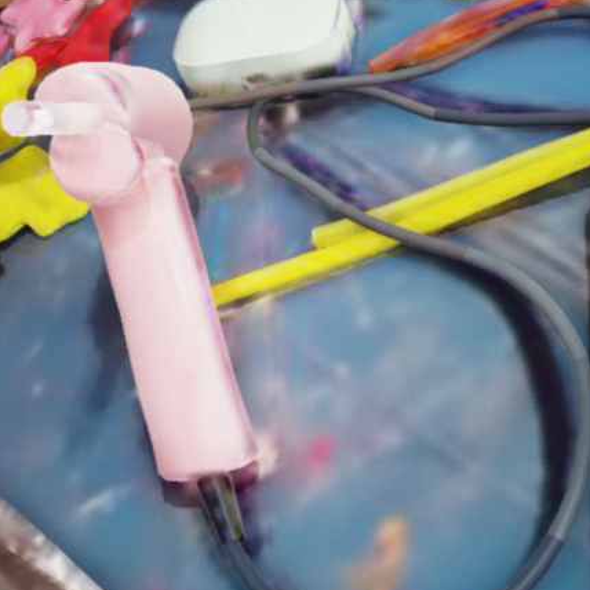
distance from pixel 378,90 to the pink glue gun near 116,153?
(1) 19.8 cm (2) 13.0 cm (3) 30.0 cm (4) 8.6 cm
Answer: (2) 13.0 cm
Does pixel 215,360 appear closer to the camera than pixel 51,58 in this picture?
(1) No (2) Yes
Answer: (2) Yes
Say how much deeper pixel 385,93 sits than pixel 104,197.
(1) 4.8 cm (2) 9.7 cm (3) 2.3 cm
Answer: (2) 9.7 cm
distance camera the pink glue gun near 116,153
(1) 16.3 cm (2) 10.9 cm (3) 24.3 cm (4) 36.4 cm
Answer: (3) 24.3 cm
